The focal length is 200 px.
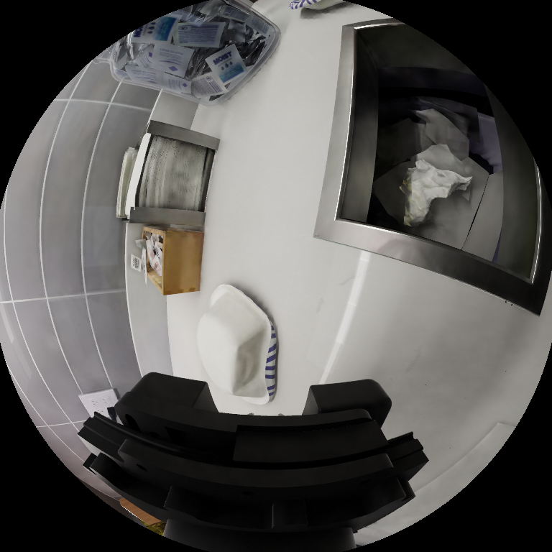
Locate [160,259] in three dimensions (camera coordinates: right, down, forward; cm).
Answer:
(-16.3, -2.3, 24.3)

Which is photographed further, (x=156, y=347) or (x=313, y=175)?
(x=156, y=347)

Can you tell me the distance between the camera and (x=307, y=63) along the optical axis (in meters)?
0.126

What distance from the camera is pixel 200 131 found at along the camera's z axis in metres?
0.284

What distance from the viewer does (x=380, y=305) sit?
0.119 meters

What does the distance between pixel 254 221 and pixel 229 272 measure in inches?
2.79

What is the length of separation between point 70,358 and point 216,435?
0.551 meters

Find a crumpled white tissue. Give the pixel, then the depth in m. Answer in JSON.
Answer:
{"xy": [414, 187], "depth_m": 0.202}

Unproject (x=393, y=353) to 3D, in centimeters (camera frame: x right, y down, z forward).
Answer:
(8.2, 5.5, 11.3)

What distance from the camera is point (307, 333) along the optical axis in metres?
0.161

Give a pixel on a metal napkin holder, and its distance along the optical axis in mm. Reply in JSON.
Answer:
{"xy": [138, 215], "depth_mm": 192}

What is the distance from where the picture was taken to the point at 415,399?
9.8 cm

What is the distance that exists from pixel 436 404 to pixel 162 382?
0.167 m

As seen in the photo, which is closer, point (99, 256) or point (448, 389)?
point (448, 389)

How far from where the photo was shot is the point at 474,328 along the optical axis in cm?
7.4

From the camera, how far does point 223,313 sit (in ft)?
0.636

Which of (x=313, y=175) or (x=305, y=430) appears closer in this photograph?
(x=305, y=430)

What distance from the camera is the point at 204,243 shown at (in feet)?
0.882

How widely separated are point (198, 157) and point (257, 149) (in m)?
0.105
